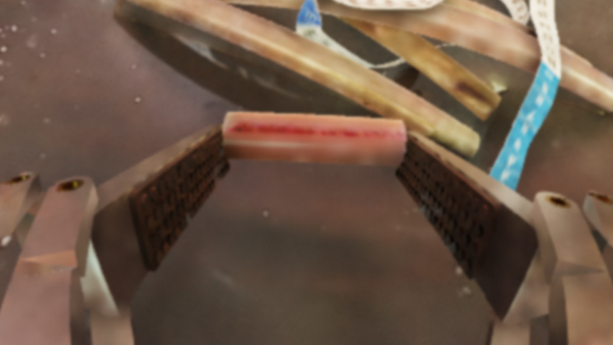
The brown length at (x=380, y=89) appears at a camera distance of 0.149 meters.
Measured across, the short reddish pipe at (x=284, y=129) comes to 0.019 meters.
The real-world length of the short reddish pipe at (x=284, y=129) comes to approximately 0.073 meters.
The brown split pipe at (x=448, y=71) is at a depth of 0.166 meters.
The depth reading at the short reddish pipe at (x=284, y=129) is 0.113 meters.
